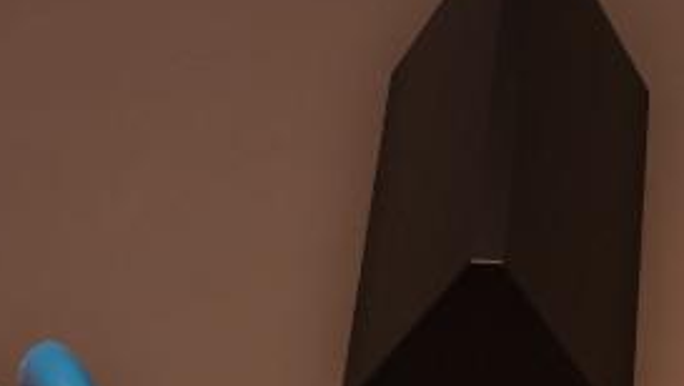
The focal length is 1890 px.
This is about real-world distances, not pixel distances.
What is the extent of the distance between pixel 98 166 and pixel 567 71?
2.40 inches

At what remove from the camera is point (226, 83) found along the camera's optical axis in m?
0.239

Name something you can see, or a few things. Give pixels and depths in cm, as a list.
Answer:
- black triangular block [529, 246]: 18.8 cm

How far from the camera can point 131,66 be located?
24.2 cm

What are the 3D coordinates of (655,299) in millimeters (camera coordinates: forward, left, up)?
(217, -36, -12)

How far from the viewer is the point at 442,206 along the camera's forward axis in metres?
0.197

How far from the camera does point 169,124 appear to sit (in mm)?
236

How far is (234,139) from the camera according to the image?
0.767 feet

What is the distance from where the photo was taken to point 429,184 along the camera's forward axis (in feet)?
0.669

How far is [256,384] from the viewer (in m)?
0.213

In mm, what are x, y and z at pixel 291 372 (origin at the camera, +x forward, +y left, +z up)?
(213, 6, -20)

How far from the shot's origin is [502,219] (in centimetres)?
18.4
